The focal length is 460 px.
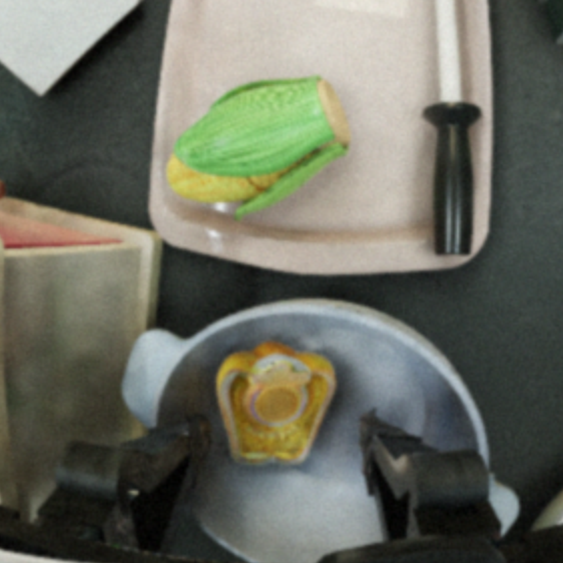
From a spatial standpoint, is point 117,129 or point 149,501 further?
point 117,129

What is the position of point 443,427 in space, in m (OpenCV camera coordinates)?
(0.065, 0.064, 0.178)

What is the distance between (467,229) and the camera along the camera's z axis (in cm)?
15.4

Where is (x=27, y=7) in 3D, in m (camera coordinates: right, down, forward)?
(-0.124, -0.119, 0.162)

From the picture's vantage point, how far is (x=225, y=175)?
0.159 meters

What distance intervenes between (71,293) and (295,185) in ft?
0.316

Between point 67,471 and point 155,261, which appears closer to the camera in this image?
point 67,471

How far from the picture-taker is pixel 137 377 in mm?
168

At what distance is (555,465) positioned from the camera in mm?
181

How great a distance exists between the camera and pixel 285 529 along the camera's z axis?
7.37 inches

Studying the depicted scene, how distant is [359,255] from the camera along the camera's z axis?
0.588ft

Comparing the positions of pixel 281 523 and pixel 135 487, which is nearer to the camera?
pixel 135 487

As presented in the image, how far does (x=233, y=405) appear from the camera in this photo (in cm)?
18.5

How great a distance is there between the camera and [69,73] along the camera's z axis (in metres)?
0.224

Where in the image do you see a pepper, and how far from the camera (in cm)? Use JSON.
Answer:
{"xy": [273, 427], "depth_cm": 19.3}

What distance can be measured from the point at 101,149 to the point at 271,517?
0.653ft

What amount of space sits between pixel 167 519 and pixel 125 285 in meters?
0.104

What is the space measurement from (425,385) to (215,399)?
0.295 ft
